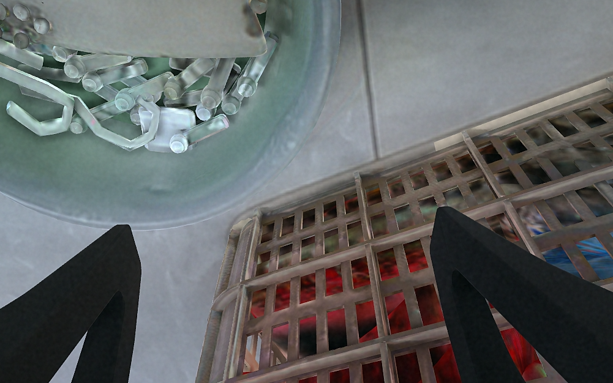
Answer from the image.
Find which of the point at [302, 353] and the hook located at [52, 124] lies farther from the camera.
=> The point at [302, 353].
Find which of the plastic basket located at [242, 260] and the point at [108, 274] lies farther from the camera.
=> The plastic basket located at [242, 260].
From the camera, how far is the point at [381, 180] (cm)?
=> 42.5 centimeters.
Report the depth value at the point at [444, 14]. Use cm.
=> 36.7 centimeters.
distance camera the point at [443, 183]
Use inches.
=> 15.2 inches.
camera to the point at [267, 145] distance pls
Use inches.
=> 13.5 inches.
